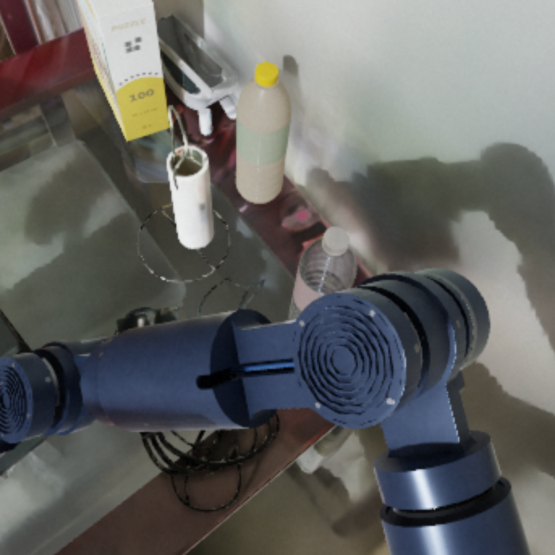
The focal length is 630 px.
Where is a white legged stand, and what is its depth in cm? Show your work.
Pixel: (177, 60)
Edges: (161, 19), (230, 118)
Span in pixels = √((230 − 161)² + (118 − 19)²) = 121 px
Physical span ≈ 19.6 cm
Depth = focal length × physical span / span in pixels = 630 × 19.6 / 121 = 102.0 cm
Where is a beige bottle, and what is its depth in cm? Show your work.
Pixel: (256, 149)
Edges: (236, 140), (288, 140)
Span in pixels = 288 − 236 = 52 px
Physical span ≈ 7.2 cm
Depth = focal length × physical span / span in pixels = 630 × 7.2 / 52 = 87.2 cm
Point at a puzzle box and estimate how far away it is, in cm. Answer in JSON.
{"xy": [125, 29], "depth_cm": 85.5}
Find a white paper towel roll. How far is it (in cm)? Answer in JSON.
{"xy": [186, 212], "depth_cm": 85.6}
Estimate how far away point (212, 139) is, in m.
1.07
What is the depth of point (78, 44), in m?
1.14
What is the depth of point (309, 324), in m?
0.36
